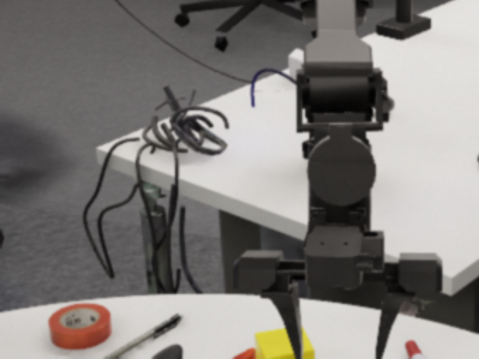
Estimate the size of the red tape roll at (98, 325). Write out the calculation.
Real size ≈ 6.4 cm
Edge pixels: (49, 330), (111, 322)
Size in the image = √((111 - 49)² + (330 - 322)²) = 63 px
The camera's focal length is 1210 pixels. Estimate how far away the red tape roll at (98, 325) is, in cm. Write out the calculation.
Distance = focal length · real size / size in the image = 1210 · 6.4 / 63 = 122.9 cm
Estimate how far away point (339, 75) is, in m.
1.060
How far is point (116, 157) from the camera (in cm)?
166.9
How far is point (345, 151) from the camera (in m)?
0.991
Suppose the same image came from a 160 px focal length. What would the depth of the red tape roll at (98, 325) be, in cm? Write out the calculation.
Distance = focal length · real size / size in the image = 160 · 6.4 / 63 = 16.3 cm
